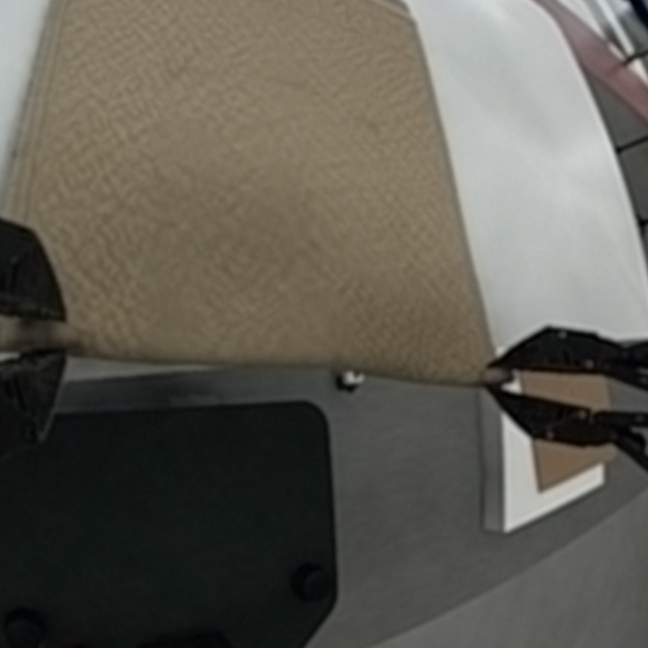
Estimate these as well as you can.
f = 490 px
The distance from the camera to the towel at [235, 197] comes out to 0.262 metres.
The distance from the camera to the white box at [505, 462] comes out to 1.412 metres.
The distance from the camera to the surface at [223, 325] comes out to 0.230 metres.
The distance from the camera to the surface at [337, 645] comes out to 1.096 metres.
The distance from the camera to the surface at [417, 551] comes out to 1.286 metres.
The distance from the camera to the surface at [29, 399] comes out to 0.133 metres.
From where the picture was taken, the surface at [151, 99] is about 0.265 metres away.
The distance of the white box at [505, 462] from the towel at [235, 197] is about 1.394 metres.
